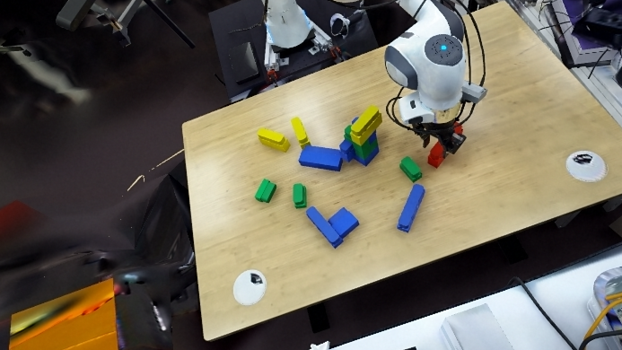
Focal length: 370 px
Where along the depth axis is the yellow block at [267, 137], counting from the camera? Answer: 45.0 inches
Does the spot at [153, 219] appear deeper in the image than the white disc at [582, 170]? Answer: Yep
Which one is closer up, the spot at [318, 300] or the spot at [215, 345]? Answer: The spot at [318, 300]
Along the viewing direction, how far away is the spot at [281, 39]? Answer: 53.8 inches
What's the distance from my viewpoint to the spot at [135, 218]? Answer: 84.9 inches
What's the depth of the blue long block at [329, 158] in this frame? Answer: 42.6 inches
